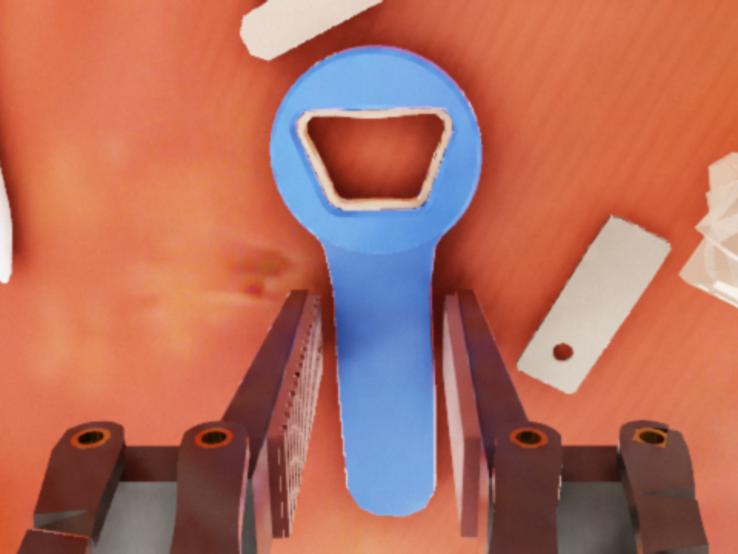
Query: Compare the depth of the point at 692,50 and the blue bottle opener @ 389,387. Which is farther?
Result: Between the point at 692,50 and the blue bottle opener @ 389,387, the object deeper in the scene is the blue bottle opener @ 389,387.
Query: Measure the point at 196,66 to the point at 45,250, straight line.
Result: A string stretched from the point at 196,66 to the point at 45,250 would measure 65mm.
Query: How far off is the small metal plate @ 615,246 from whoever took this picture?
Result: The z-distance from the camera to the small metal plate @ 615,246 is 201mm.
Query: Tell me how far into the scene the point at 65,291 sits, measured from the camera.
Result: The distance between the lens and the point at 65,291 is 225mm.
